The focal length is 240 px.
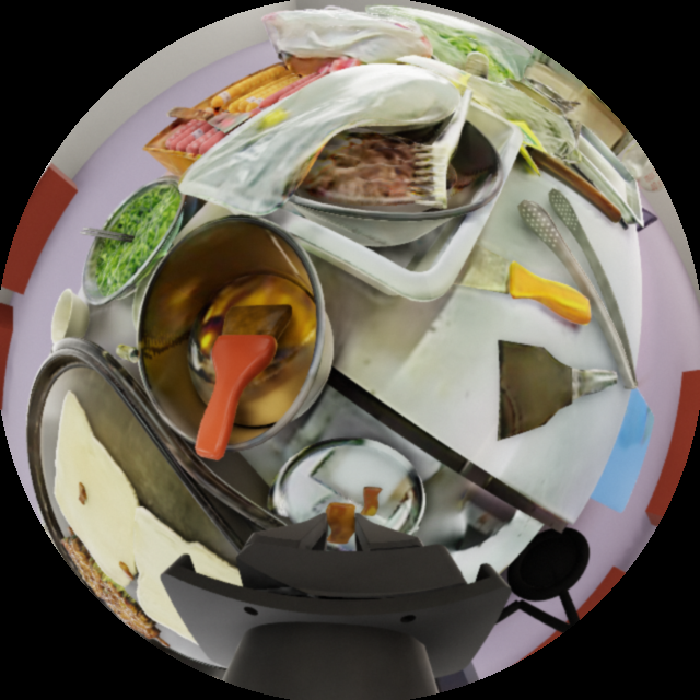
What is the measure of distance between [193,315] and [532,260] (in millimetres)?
370

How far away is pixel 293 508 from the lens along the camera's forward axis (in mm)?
212

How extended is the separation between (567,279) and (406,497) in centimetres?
32.6

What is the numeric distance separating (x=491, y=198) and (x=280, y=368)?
0.679 ft

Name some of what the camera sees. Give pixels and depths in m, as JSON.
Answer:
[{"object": "translucent plastic bag", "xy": [290, 136], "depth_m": 0.110}, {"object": "pale flatbread", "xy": [113, 488], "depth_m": 0.149}, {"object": "brown wooden stick", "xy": [560, 174], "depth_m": 0.221}, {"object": "grey handled scraper", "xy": [541, 382], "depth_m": 0.191}]

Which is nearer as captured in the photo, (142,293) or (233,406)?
(233,406)

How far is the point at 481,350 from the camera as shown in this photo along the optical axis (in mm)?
205

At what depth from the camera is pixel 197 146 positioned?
21.7cm

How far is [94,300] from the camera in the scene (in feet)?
0.647

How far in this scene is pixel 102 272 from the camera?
0.228 meters

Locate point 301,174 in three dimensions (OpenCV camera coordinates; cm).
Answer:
(-3.0, -10.7, 12.0)

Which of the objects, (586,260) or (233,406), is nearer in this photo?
(233,406)

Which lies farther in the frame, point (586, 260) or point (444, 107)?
point (586, 260)

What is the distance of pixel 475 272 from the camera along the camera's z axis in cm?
21.2

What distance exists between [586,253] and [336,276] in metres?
0.356

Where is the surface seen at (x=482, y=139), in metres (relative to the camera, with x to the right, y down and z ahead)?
(0.127, -0.200, 0.146)

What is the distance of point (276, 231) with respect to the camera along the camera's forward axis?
12.3 centimetres

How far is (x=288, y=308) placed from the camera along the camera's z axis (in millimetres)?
194
